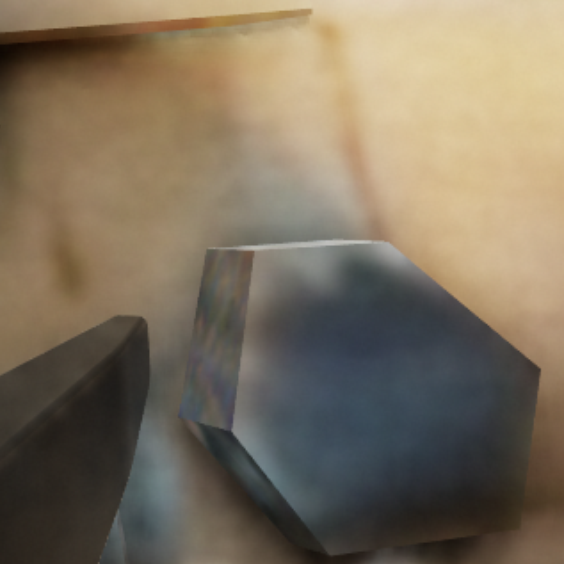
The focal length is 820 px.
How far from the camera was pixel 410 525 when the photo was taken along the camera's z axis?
10.8cm

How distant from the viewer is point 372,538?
0.108m

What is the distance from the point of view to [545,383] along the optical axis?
0.124 meters

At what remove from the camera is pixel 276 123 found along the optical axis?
0.131 m

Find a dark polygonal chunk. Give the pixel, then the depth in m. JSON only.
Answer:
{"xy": [431, 449], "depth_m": 0.108}

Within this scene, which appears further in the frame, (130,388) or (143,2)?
(143,2)

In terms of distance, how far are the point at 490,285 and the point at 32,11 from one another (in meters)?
0.083

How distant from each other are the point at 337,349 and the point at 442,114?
4.7 cm

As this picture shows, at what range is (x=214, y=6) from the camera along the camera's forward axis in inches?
5.14

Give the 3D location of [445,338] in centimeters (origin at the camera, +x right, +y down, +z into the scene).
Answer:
(2.2, 0.8, 11.1)

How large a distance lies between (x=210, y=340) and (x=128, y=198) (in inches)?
1.09

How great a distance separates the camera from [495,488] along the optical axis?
109mm

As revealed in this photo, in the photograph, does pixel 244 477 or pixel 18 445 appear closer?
pixel 18 445

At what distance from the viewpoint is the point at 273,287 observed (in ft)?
0.363

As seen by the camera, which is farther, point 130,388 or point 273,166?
point 273,166

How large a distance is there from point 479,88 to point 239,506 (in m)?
0.076

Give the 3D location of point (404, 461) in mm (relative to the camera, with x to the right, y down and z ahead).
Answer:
(16, 24, 108)

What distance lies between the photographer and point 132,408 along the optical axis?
0.338 feet
